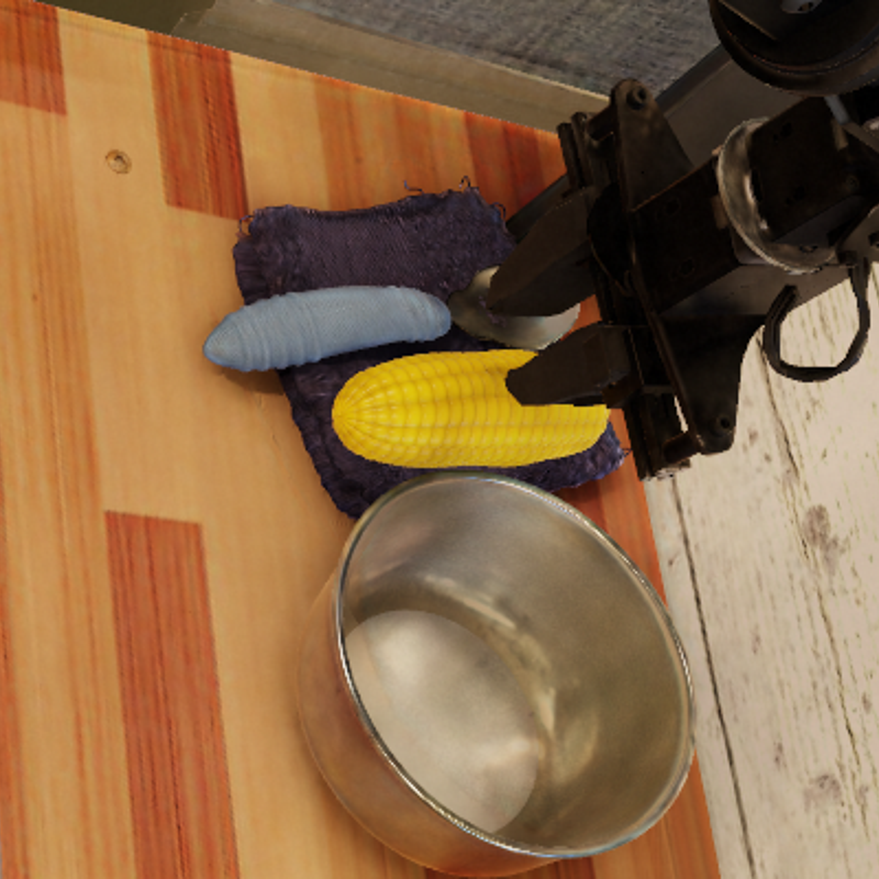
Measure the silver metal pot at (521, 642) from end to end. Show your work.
Actual span ≈ 11.7 cm
Edge pixels: (319, 593), (683, 782)
Span in pixels = √((683 − 319)² + (782 − 593)²) = 410 px
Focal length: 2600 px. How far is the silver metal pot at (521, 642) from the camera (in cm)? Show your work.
Distance from the camera = focal length × actual span / span in pixels = 2600 × 11.7 / 410 = 74.2 cm
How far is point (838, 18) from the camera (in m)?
0.495
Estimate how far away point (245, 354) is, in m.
0.755
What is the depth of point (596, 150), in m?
0.674
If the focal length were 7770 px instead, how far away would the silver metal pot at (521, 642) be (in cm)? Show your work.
Distance from the camera = focal length × actual span / span in pixels = 7770 × 11.7 / 410 = 221.7 cm
